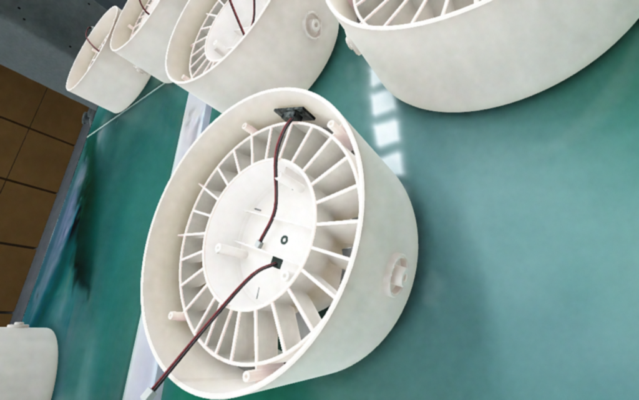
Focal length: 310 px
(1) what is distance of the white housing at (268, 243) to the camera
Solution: 179 mm
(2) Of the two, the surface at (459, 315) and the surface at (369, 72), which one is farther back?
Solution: the surface at (369, 72)
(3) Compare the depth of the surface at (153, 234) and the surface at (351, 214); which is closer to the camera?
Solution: the surface at (351, 214)
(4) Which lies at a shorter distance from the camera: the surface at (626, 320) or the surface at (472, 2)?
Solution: the surface at (626, 320)
